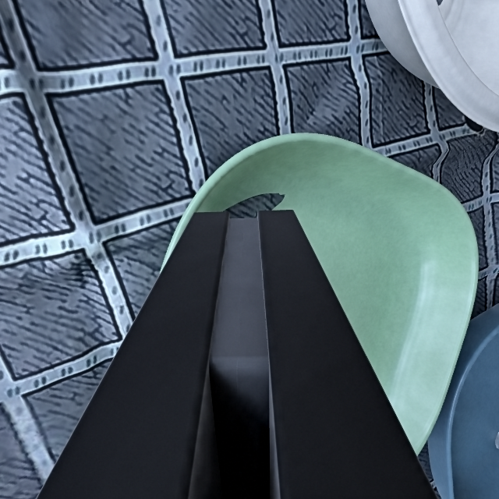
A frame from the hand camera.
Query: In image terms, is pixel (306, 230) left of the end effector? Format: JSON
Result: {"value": false}
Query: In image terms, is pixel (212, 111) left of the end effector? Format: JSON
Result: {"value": true}
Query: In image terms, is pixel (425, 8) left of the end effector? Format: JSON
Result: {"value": false}
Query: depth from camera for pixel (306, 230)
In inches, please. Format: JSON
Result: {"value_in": 5.5}
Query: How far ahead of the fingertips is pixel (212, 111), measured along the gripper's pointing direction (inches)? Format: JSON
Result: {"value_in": 2.7}
